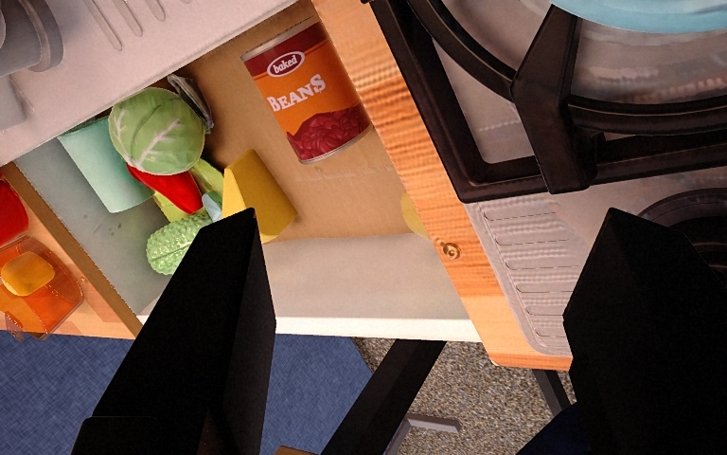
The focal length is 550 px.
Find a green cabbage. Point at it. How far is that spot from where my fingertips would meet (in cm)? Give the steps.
Where the fingertips would meet: pixel (423, 269), depth ≈ 9.4 cm
Green cabbage: pixel (168, 149), depth ≈ 35.4 cm
Forward = object depth - fingertip depth = 35.4 - 9.4 = 26.0 cm
Right of the fingertips ≈ -13.6 cm
Down from the fingertips ≈ -5.7 cm
Distance = sqrt(forward^2 + right^2 + down^2) = sqrt(26.0^2 + (-13.6)^2 + (-5.7)^2) = 29.9 cm
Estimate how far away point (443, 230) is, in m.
0.200
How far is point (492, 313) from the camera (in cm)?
21.2
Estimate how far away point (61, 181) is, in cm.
41.4
